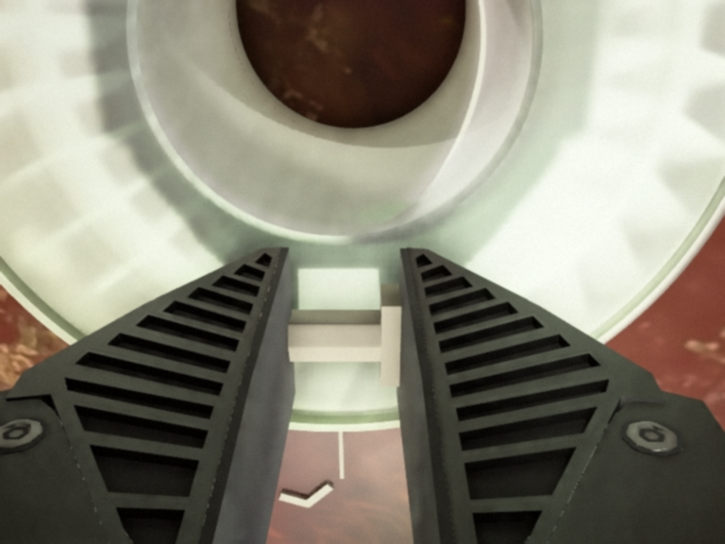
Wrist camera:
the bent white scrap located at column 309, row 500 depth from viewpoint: 0.260 metres
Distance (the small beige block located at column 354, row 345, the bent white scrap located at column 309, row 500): 0.166 metres
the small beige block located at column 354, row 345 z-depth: 0.111 metres
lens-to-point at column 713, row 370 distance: 0.241 metres
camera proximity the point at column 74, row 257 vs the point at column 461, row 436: the point at column 461, row 436
